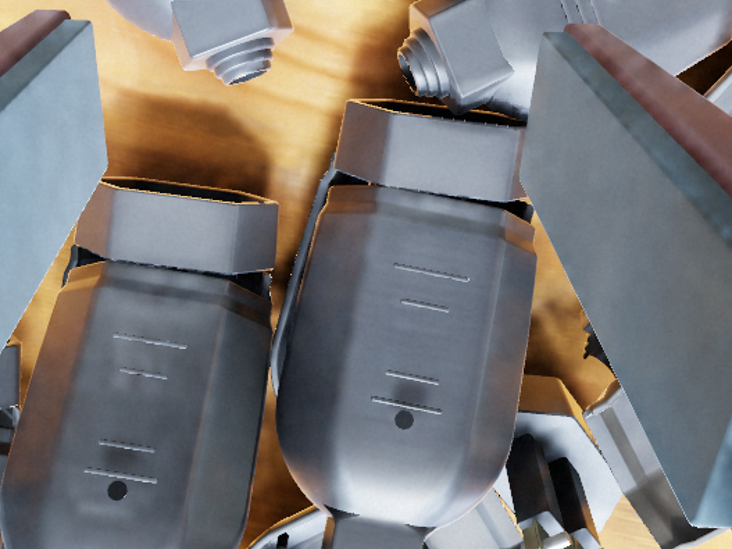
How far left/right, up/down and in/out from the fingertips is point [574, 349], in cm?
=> right: 5.8 cm / down: 7.5 cm / forward: 4.7 cm
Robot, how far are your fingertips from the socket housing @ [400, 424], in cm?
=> 6.5 cm
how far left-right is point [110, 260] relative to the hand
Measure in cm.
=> left: 3.9 cm
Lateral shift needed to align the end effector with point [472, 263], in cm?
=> right: 2.8 cm
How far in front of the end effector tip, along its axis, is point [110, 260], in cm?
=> 3.1 cm
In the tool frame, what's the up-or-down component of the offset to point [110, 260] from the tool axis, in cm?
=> down: 4.4 cm
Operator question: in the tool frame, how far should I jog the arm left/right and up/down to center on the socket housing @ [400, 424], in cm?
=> right: 1.5 cm / down: 6.3 cm
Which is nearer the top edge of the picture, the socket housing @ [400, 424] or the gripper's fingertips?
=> the gripper's fingertips
